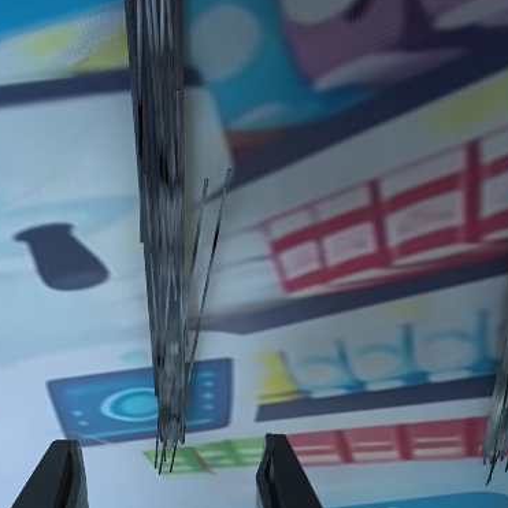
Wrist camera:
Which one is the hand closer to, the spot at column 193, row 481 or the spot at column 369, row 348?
spot at column 369, row 348

